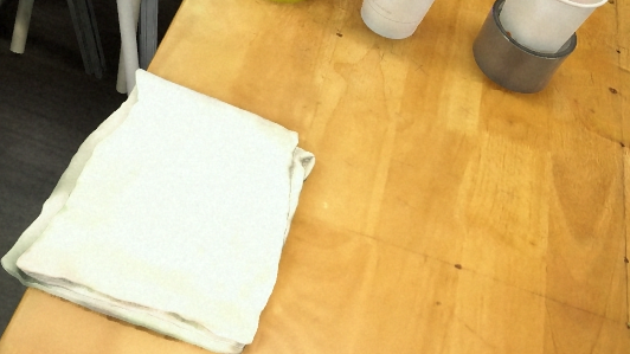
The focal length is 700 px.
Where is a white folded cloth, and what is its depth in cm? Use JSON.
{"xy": [154, 200], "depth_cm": 51.9}
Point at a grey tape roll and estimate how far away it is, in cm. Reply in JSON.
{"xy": [497, 58], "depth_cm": 68.6}
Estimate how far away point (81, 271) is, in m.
0.477
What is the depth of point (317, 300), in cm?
52.7
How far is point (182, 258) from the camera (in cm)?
50.1
